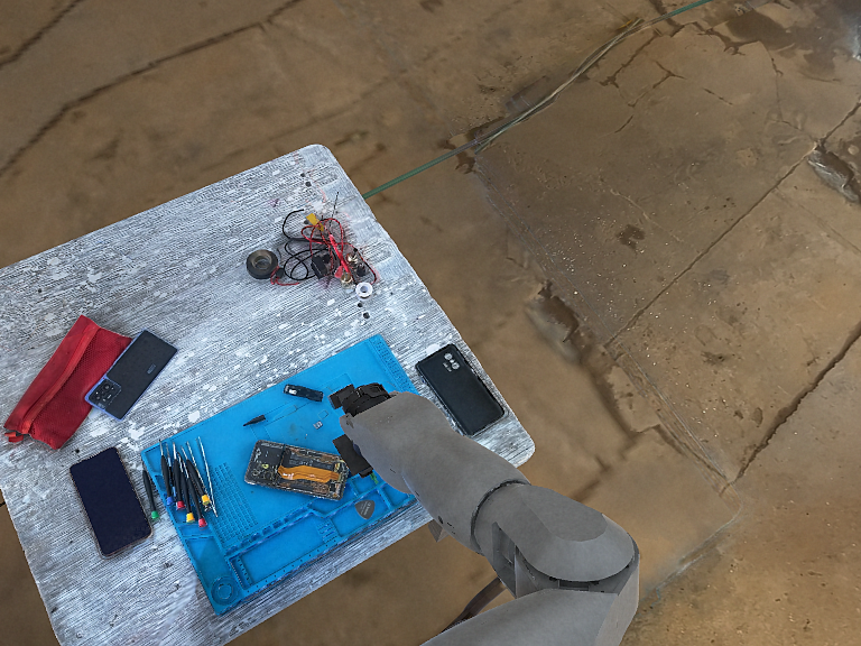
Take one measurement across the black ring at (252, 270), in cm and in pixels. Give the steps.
Real span ≈ 6.1 cm
Opposite edges: (246, 264), (279, 264)
Span in the image = 279 − 246 = 33 px
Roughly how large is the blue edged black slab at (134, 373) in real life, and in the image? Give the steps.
Real span ≈ 16.0 cm
Opposite edges: (102, 411), (163, 340)
Span in the image = √((163 − 102)² + (411 − 340)²) = 94 px
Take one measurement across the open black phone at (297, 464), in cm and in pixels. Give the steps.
Real span ≈ 7.7 cm
Opposite edges: (293, 492), (301, 447)
Span in the image = √((301 − 293)² + (492 − 447)²) = 46 px
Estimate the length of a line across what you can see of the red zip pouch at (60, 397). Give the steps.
Real span ≈ 22.2 cm
Opposite edges: (33, 438), (106, 328)
Span in the image = √((106 − 33)² + (438 − 328)²) = 132 px
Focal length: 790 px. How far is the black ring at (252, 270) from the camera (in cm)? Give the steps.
Distance from the camera = focal length × real span ÷ span in the image = 790 × 6.1 ÷ 33 = 146.0 cm
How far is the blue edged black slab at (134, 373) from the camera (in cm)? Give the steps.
Distance from the camera = focal length × real span ÷ span in the image = 790 × 16.0 ÷ 94 = 134.5 cm
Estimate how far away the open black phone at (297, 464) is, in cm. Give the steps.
Distance from the camera = focal length × real span ÷ span in the image = 790 × 7.7 ÷ 46 = 132.2 cm
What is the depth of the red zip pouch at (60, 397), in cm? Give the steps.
Distance from the camera = focal length × real span ÷ span in the image = 790 × 22.2 ÷ 132 = 132.9 cm
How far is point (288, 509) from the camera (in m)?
1.29
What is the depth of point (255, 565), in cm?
124.6
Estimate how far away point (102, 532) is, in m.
1.25
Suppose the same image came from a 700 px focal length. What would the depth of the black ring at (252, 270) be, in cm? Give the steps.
Distance from the camera = focal length × real span ÷ span in the image = 700 × 6.1 ÷ 33 = 129.4 cm
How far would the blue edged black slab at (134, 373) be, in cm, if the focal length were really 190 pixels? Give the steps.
Distance from the camera = focal length × real span ÷ span in the image = 190 × 16.0 ÷ 94 = 32.3 cm
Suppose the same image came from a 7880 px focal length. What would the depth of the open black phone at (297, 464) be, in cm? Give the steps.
Distance from the camera = focal length × real span ÷ span in the image = 7880 × 7.7 ÷ 46 = 1319.0 cm
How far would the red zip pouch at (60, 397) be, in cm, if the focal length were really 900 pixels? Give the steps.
Distance from the camera = focal length × real span ÷ span in the image = 900 × 22.2 ÷ 132 = 151.4 cm
